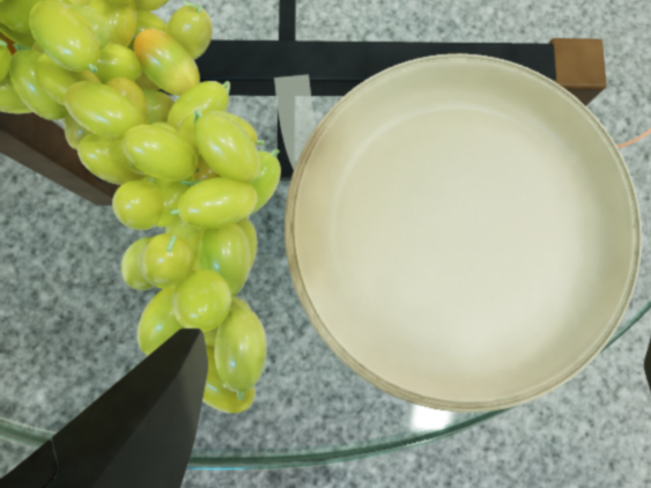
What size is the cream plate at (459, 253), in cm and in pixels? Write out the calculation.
True span ≈ 19.4 cm
Opposite edges: (463, 54), (463, 412)
Span in the image = 412 − 54 = 358 px
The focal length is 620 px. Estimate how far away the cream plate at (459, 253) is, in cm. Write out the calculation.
Distance from the camera = focal length × true span / span in the image = 620 × 19.4 / 358 = 33.6 cm
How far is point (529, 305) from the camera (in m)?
0.354
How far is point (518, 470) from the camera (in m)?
0.707
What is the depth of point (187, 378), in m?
0.109
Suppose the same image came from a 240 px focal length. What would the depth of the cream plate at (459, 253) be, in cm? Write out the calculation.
Distance from the camera = focal length × true span / span in the image = 240 × 19.4 / 358 = 13.0 cm
